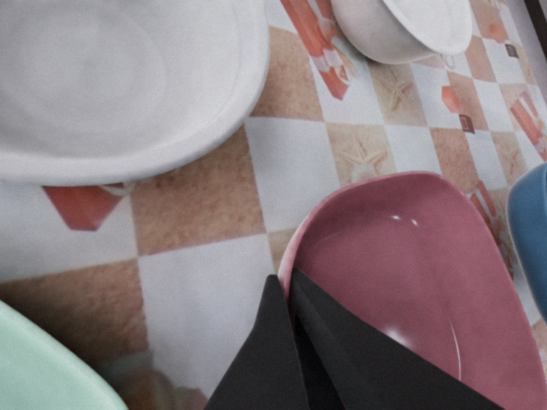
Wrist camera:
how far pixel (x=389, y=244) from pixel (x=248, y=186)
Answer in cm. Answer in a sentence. distance from pixel (x=389, y=244) to pixel (x=248, y=186) is roughly 8.3 centimetres
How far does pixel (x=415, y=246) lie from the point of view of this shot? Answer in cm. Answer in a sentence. The depth of pixel (x=415, y=246) is 15.6 centimetres.
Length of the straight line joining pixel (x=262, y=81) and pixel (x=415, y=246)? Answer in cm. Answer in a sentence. From pixel (x=262, y=81) to pixel (x=415, y=246) it is 12.9 centimetres.
